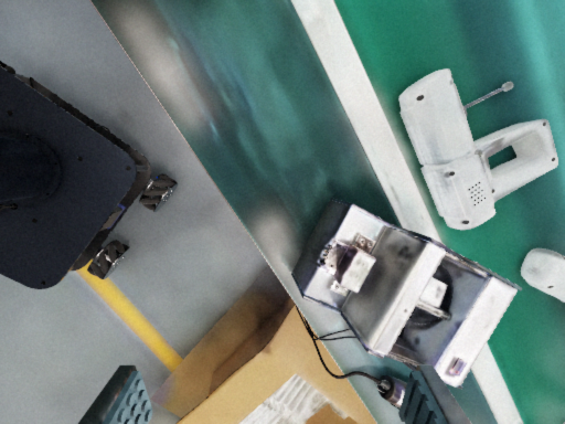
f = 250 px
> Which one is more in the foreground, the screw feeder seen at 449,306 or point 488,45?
screw feeder seen at 449,306
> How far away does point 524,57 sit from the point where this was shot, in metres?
0.380
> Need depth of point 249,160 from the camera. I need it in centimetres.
32.6
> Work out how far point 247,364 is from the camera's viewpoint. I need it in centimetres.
74.0
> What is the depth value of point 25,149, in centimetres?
60.7
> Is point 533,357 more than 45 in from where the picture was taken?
no
